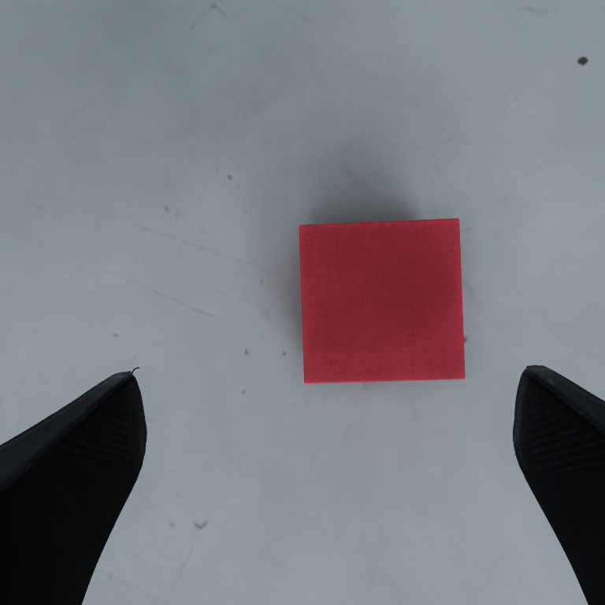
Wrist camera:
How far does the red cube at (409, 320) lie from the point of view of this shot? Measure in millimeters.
154
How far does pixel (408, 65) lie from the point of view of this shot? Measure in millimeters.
205
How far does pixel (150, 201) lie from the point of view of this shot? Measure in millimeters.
209
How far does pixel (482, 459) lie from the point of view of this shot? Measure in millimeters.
202
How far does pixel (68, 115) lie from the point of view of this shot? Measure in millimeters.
211
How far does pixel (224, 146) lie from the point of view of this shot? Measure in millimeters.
208
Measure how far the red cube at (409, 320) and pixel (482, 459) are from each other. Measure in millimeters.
86
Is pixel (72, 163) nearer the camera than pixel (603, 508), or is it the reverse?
pixel (603, 508)
